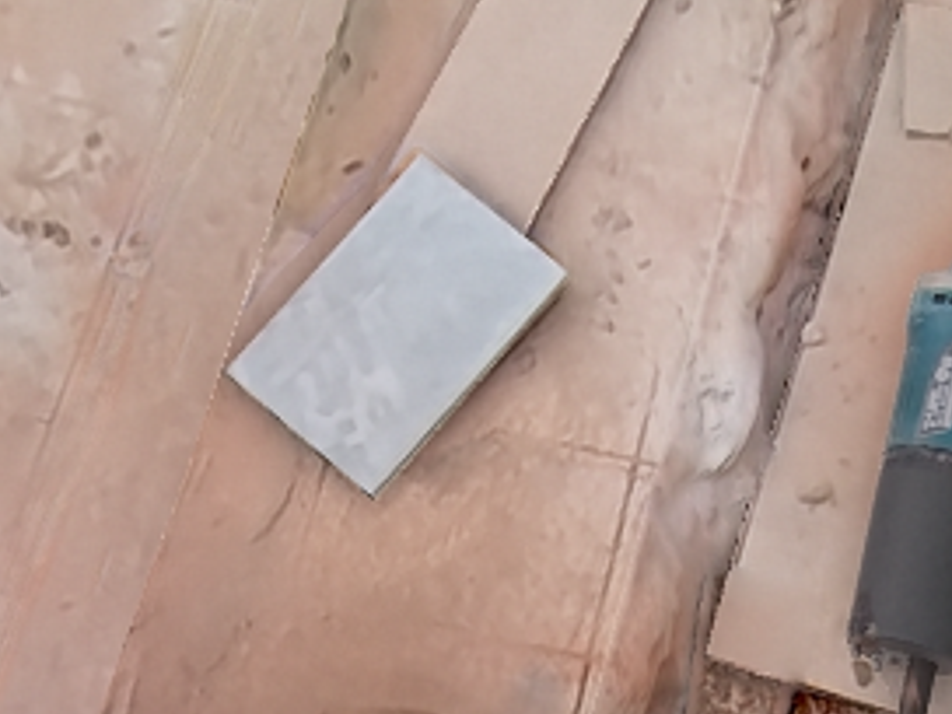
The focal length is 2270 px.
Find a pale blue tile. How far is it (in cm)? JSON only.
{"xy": [393, 358], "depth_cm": 115.3}
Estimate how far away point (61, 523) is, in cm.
129.6
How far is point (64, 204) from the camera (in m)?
1.378
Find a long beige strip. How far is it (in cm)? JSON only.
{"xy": [470, 131], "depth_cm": 120.9}
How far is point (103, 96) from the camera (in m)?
1.408
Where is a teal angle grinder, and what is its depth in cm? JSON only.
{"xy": [925, 547], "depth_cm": 110.2}
